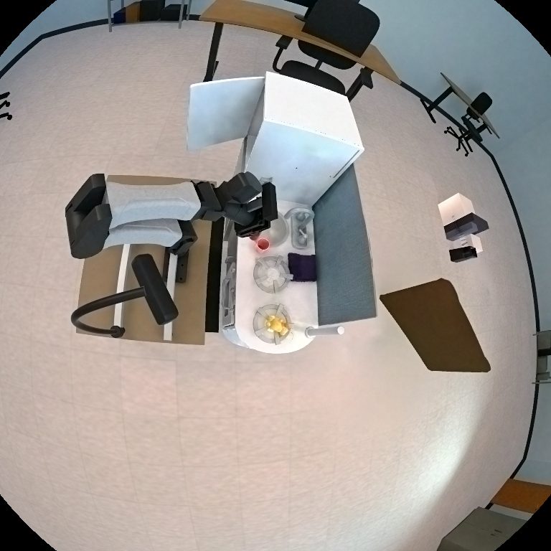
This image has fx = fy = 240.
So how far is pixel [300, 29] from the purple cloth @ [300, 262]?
1700 millimeters

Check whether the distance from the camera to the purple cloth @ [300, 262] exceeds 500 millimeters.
Yes

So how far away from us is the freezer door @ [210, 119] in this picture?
695 millimeters

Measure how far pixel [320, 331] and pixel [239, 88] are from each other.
827 millimeters

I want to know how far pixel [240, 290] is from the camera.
797 millimeters

